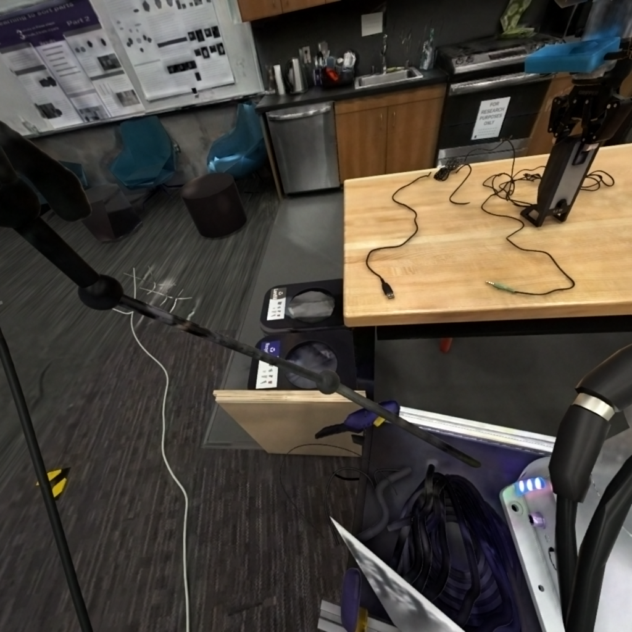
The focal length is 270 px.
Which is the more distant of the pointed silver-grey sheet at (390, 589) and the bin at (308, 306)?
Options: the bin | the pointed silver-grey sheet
the bin
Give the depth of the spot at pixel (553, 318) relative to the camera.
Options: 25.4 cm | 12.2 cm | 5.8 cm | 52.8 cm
52.8 cm
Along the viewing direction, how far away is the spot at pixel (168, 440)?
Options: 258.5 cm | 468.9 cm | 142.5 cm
142.5 cm
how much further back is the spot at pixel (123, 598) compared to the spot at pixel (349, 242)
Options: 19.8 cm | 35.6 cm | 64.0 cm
35.6 cm
